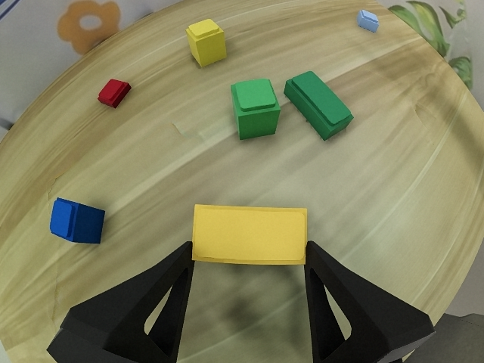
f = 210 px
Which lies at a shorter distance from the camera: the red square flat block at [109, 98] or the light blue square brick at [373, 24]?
red square flat block
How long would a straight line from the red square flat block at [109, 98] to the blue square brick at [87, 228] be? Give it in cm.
13.9
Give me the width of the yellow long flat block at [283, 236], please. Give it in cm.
3.2
